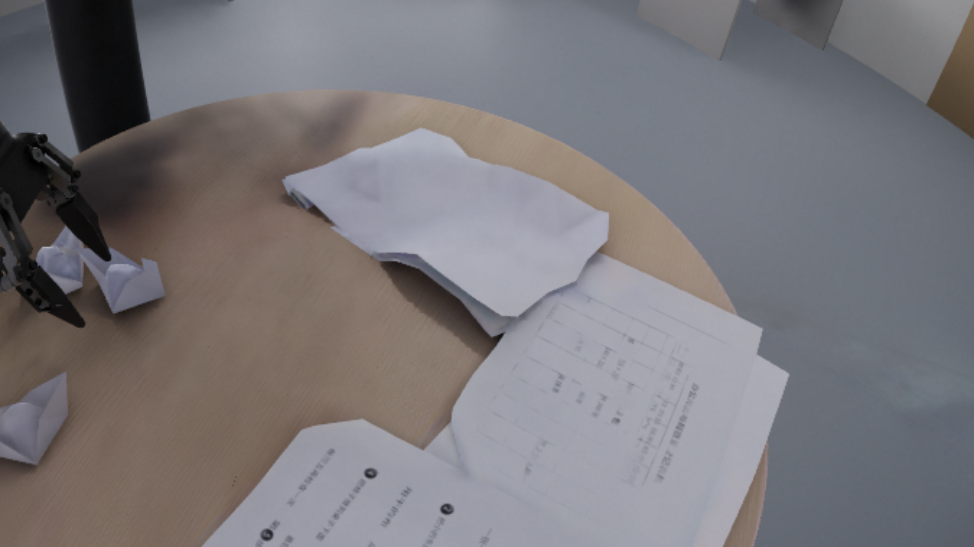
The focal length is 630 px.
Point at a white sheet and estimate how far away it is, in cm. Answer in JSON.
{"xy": [749, 449], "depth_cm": 48.5}
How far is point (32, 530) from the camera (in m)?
0.34
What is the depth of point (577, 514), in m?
0.43
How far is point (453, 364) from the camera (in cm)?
50.6
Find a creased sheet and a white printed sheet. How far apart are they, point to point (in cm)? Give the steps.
Creased sheet: pixel (507, 267), depth ≈ 57.6 cm
White printed sheet: pixel (619, 425), depth ≈ 48.4 cm
Offset across the image ≈ 15.8 cm
Depth offset = 57.6 - 48.4 = 9.2 cm
Distance = sqrt(offset across the image^2 + depth offset^2) = sqrt(15.8^2 + 9.2^2) = 18.3 cm
